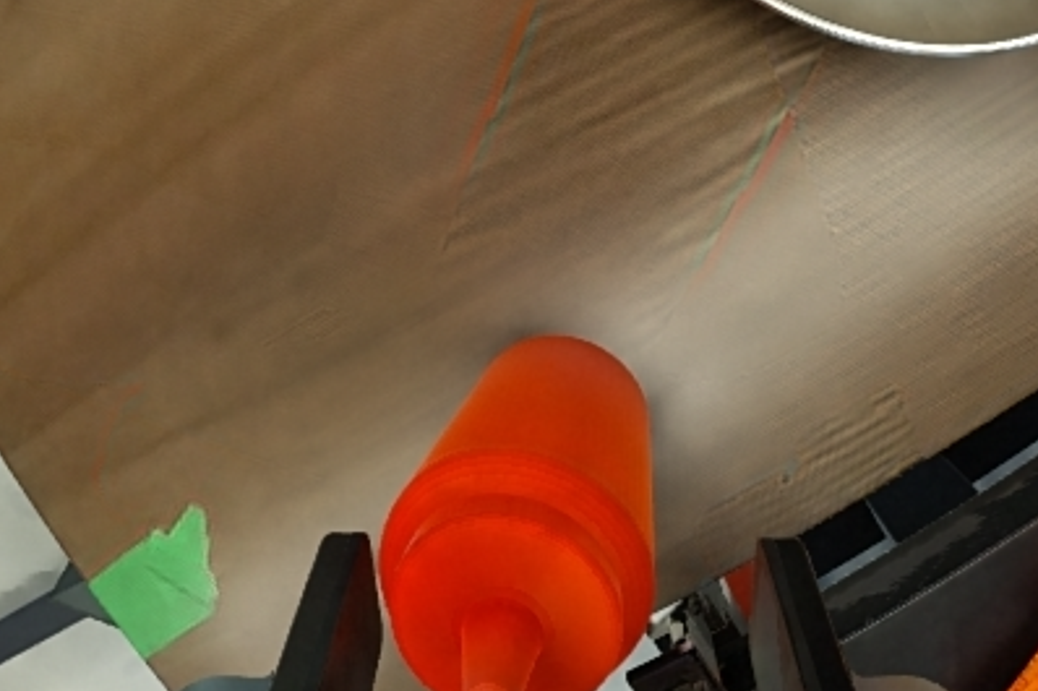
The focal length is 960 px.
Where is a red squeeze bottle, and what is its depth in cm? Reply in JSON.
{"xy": [585, 436], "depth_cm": 13.4}
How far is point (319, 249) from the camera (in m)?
0.196
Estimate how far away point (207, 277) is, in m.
0.197
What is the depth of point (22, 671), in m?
1.007
